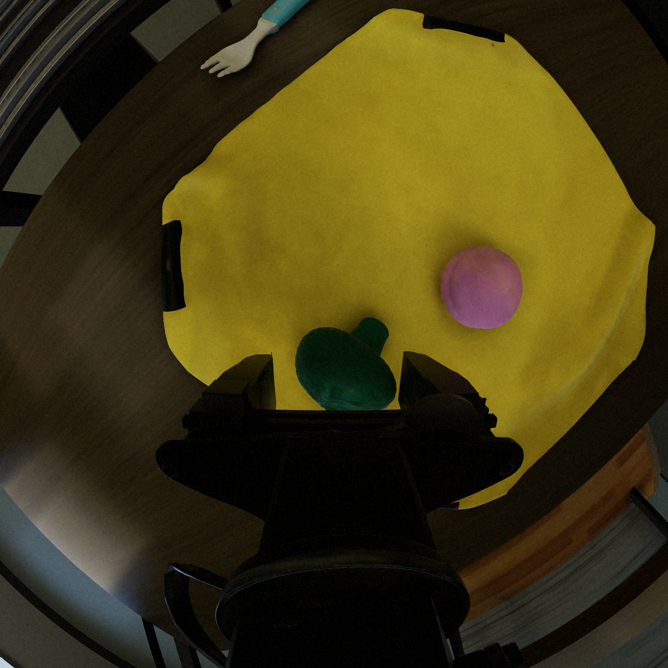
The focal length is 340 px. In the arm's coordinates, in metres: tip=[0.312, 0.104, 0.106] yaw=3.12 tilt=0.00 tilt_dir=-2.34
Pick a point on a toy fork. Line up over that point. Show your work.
Toy fork: pixel (279, 9)
Spot straight below the gripper: (338, 359)
Offset right in the picture: about -0.034 m
Offset up in the picture: about 0.205 m
Picture right, in the arm's axes = (cos(yaw), sin(yaw)) = (cos(3.12), sin(3.12)) = (-1.000, 0.022)
Picture up, in the arm's axes = (-sin(yaw), cos(yaw)) = (-0.022, -1.000)
Move = offset right * picture right + offset up * picture up = -0.034 * (-1.000, 0.022) + 0.205 * (-0.022, -1.000) = (0.029, -0.206) m
Target = tip + move = (0.312, 0.104) + (0.029, -0.206) = (0.341, -0.102) m
Distance to move = sqrt(0.029^2 + (-0.206)^2) = 0.208 m
Lined up already (within 0.02 m)? 0.208 >= 0.02, so no
